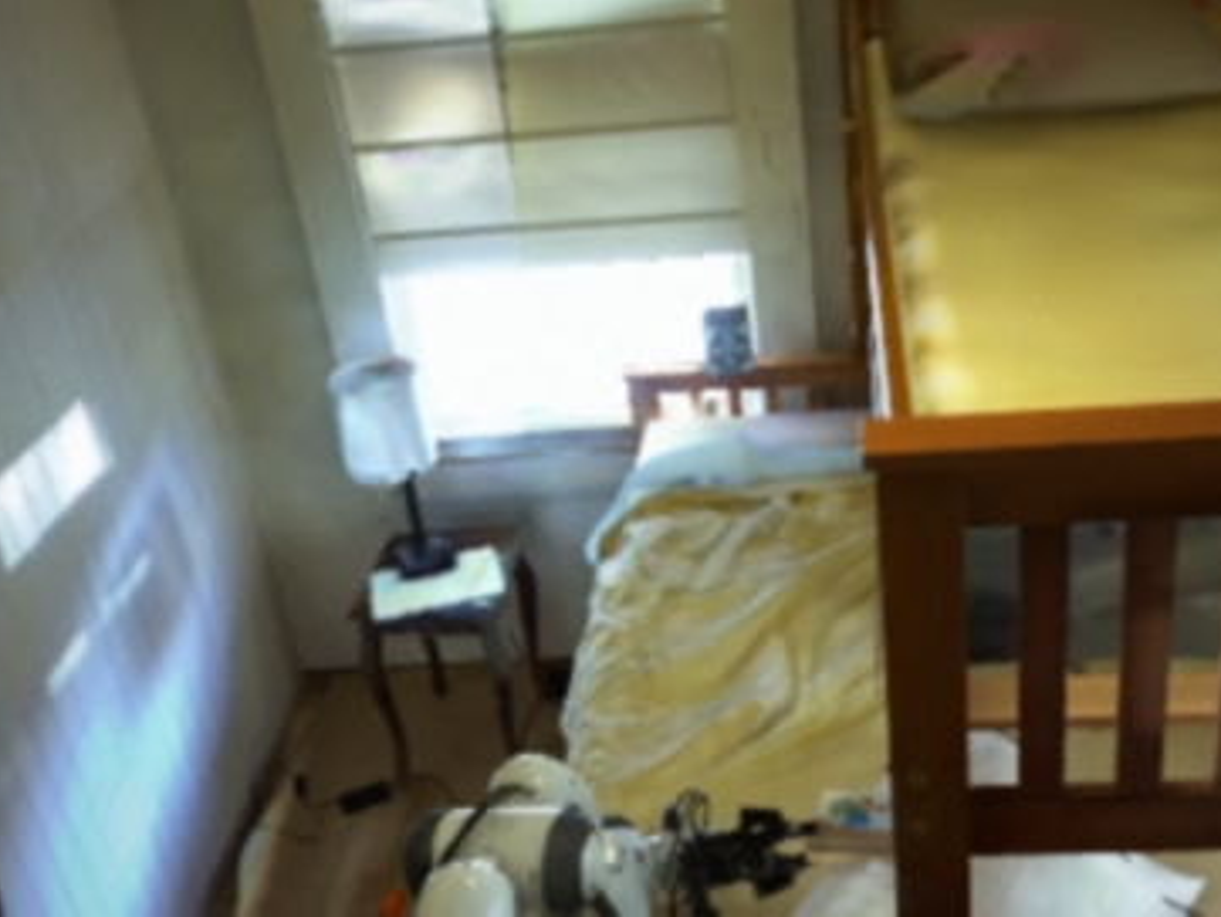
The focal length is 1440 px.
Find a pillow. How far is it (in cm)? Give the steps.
Pixel: (928, 45)
Edges: (883, 50), (1207, 23)
Span in the image = √((1207 - 883)² + (50 - 23)²) = 325 px
Actual span ≈ 54.5 cm
Depth = focal length × actual span / span in the image = 1440 × 54.5 / 325 = 241.5 cm
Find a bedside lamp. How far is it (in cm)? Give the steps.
Pixel: (373, 448)
Edges: (348, 476), (435, 455)
Span in the image = √((435 - 348)² + (476 - 455)²) = 89 px
Actual span ≈ 21.0 cm
Depth = focal length × actual span / span in the image = 1440 × 21.0 / 89 = 339.8 cm
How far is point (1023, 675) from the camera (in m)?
1.302
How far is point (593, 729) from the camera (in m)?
2.504
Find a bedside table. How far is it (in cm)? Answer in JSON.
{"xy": [397, 593], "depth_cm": 346.1}
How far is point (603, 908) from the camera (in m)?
1.738
